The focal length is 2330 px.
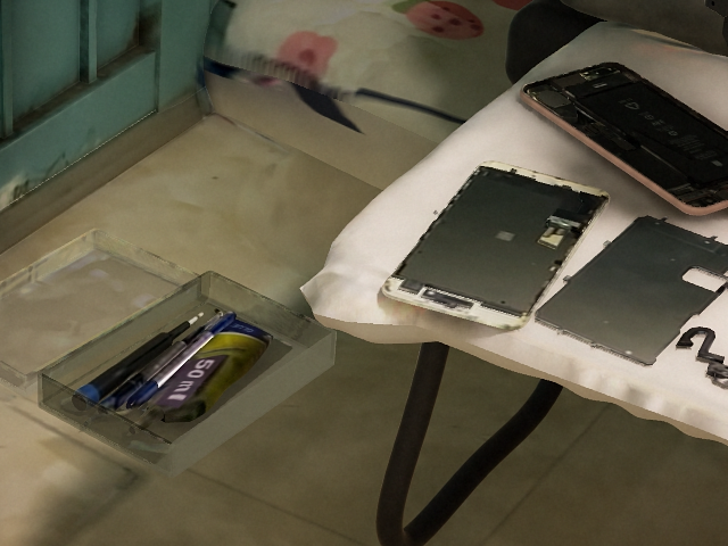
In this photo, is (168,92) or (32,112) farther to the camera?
(168,92)

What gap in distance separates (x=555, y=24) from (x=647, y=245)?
0.343 metres

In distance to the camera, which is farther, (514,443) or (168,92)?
(168,92)

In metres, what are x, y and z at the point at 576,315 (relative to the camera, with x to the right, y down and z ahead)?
(0.108, 0.022, 1.183)

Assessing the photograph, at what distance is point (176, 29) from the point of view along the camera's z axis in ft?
5.777

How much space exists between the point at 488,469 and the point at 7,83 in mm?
440

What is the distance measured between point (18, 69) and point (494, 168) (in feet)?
1.524

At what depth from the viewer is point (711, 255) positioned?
124.1cm

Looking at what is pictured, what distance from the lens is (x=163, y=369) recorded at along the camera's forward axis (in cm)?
151.8

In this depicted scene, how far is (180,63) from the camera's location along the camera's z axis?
5.847 feet

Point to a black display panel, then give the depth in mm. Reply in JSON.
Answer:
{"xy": [520, 248], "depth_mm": 1230}

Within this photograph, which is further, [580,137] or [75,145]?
[75,145]

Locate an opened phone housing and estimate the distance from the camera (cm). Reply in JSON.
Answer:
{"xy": [639, 98], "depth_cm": 137.9}

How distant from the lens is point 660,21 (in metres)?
1.507

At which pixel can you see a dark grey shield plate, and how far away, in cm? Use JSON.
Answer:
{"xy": [625, 289], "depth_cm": 120.7}

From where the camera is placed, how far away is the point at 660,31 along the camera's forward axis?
1517mm

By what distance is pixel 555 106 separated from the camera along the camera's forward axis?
136.3 cm

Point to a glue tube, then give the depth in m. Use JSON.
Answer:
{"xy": [197, 397], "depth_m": 1.487}

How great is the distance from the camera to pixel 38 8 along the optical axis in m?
1.627

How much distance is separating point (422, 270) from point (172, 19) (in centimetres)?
60.2

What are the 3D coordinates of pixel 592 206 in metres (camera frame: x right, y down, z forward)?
(0.124, -0.036, 1.271)
